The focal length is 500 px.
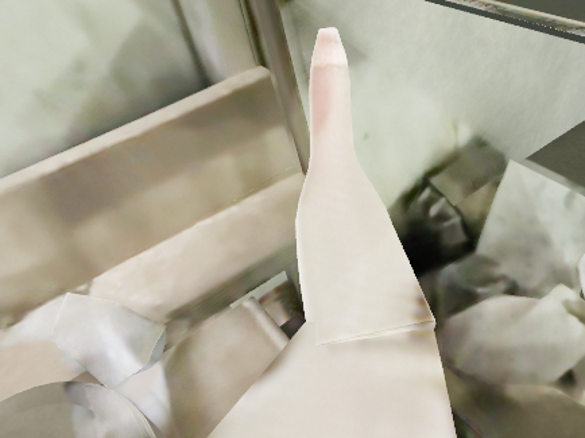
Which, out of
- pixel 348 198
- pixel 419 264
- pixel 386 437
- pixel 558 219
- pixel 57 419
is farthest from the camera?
pixel 419 264

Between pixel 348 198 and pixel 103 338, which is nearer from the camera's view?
pixel 348 198

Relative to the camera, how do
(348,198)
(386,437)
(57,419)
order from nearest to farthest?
(386,437) < (348,198) < (57,419)

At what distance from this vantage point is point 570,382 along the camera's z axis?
0.667m

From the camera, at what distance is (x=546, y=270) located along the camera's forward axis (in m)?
0.765

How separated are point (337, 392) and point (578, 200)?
78.8cm

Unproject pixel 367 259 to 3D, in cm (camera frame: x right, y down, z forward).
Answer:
(1.7, 0.9, 11.1)

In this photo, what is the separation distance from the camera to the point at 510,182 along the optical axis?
32.02 inches

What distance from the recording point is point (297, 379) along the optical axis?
9.6cm

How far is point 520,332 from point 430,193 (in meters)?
0.297

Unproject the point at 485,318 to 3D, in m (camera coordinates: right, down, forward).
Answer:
(0.269, 0.139, 0.688)

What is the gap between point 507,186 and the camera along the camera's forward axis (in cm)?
81.6

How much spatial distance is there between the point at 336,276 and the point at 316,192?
1.00 inches

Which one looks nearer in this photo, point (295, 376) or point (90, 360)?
point (295, 376)

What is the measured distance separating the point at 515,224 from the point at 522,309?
0.185m

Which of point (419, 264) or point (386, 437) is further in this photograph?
point (419, 264)

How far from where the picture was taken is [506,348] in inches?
26.50

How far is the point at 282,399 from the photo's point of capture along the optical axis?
9.4 cm

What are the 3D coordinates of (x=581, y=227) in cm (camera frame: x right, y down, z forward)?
(42.9, 1.2, 73.4)

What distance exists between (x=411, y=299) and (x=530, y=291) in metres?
0.740

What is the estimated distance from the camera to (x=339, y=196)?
123 millimetres

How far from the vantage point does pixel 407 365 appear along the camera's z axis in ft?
0.322

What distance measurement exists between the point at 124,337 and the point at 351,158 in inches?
13.37
